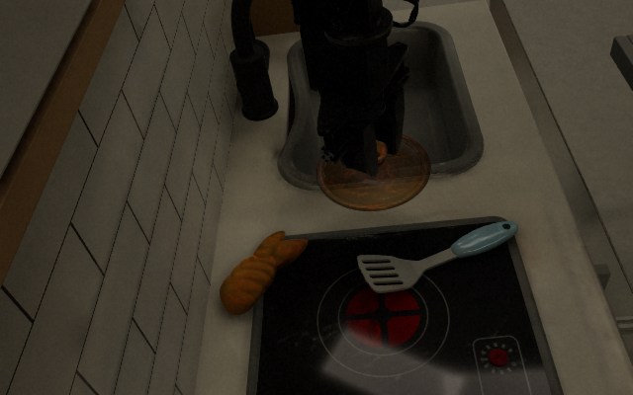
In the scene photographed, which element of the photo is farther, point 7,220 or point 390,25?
point 390,25

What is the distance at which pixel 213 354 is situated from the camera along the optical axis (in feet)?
1.378

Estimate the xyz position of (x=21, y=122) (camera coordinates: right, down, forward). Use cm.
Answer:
(-5.9, -1.5, 12.1)

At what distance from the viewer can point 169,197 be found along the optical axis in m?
0.391

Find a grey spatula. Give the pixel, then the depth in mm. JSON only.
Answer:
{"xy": [405, 268], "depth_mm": 438}

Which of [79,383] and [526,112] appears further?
[526,112]

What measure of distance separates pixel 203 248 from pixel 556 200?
0.276m

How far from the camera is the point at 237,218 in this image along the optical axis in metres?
0.506

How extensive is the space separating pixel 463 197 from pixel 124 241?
28.0 cm

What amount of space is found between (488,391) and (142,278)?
21.8cm

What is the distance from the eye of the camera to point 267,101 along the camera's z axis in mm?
585

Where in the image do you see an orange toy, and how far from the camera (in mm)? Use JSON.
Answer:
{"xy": [249, 279], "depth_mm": 438}

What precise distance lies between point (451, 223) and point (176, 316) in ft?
0.712

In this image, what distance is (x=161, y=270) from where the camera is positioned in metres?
0.364

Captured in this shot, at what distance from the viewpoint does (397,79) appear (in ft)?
1.360

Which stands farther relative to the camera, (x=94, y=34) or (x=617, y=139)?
(x=617, y=139)

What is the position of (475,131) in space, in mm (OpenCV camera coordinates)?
(139, -58, 530)

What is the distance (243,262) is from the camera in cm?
45.0

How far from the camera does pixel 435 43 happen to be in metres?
0.657
